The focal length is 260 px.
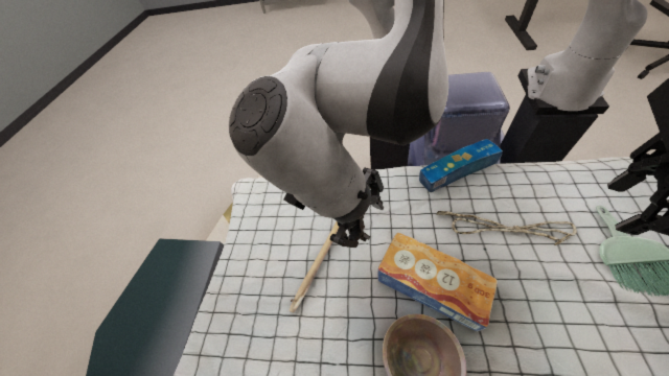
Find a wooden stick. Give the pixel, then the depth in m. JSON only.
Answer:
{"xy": [299, 295], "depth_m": 0.543}

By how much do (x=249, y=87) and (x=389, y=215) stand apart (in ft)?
1.57

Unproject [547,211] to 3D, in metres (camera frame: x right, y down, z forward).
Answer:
(0.478, 0.053, 0.594)

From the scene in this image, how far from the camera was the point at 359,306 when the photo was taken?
0.53 metres

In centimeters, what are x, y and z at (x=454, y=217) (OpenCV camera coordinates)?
(27.9, 6.9, 61.5)

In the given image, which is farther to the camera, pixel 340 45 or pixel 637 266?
pixel 637 266

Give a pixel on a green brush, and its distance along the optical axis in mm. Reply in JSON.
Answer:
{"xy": [619, 250], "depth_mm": 514}

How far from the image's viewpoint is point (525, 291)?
50.3 centimetres

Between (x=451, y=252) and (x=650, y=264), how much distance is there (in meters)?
0.35

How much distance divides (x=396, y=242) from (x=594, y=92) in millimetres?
691

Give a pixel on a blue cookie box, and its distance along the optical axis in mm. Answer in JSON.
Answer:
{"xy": [444, 167], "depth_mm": 642}

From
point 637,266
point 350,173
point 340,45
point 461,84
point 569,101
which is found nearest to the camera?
point 340,45

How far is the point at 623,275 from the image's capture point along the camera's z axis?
1.620 feet

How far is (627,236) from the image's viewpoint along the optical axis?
527 millimetres

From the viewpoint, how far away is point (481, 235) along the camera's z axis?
22.83 inches

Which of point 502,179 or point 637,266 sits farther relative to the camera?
point 502,179

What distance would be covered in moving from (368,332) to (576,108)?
32.08 inches

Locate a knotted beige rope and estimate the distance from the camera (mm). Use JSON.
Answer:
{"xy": [516, 228], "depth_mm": 567}

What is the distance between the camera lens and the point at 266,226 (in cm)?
67.1

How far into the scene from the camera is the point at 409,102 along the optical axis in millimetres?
222

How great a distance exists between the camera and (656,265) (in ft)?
1.62
